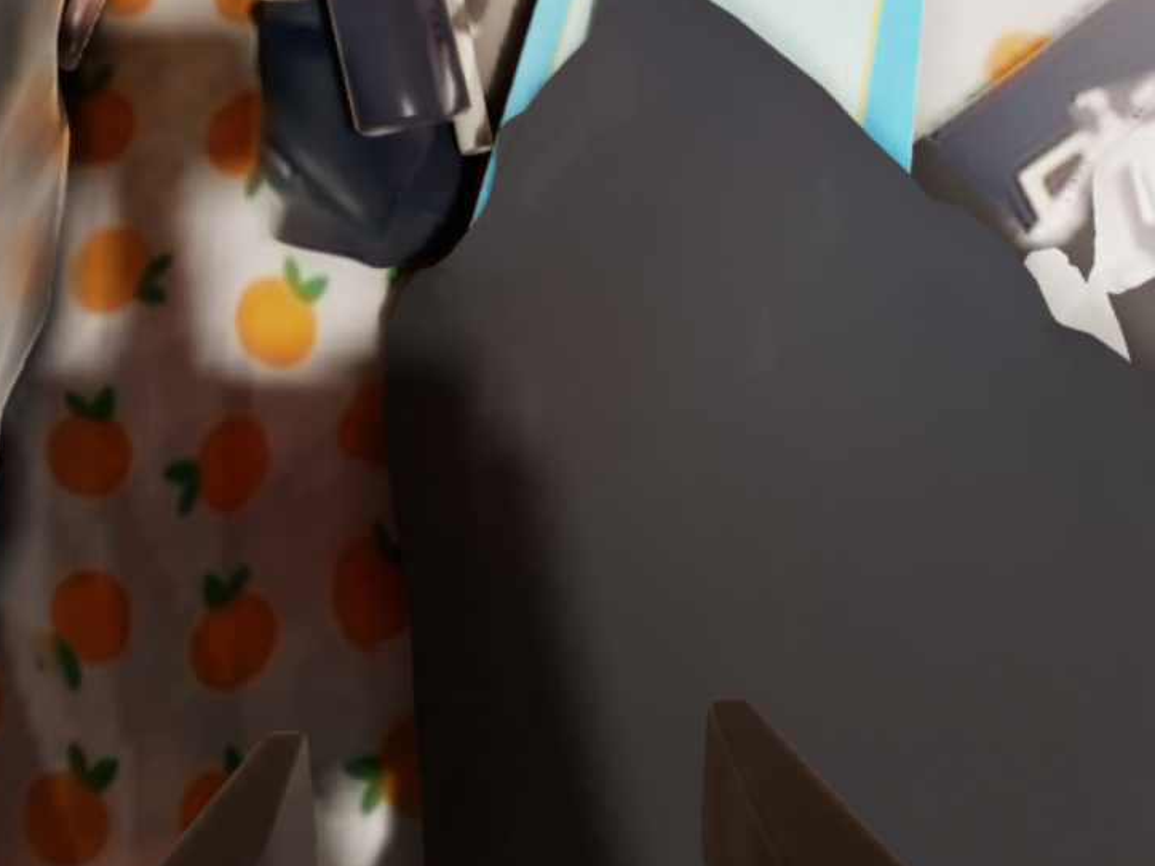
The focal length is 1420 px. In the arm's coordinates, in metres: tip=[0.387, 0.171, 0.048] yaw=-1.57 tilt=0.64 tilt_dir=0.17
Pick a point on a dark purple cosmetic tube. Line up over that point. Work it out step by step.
Dark purple cosmetic tube: at (395, 37)
Spot straight below the gripper: (599, 657)
Offset right in the picture ~ -0.035 m
Offset up in the picture ~ 0.111 m
Picture right, in the arm's axes = (cos(yaw), sin(yaw)) = (cos(-1.57), sin(-1.57)) = (0.001, -1.000)
Picture up, in the arm's axes = (-sin(yaw), cos(yaw)) = (1.000, 0.001)
Move = offset right * picture right + offset up * picture up = -0.035 * (0.001, -1.000) + 0.111 * (1.000, 0.001) = (0.111, 0.035) m
Goal = tip + move = (0.387, 0.171) + (0.111, 0.035) = (0.498, 0.206) m
Length of the move = sqrt(0.111**2 + 0.035**2) = 0.116 m
Lined up before the move (within 0.02 m)? 0.116 >= 0.02, so no
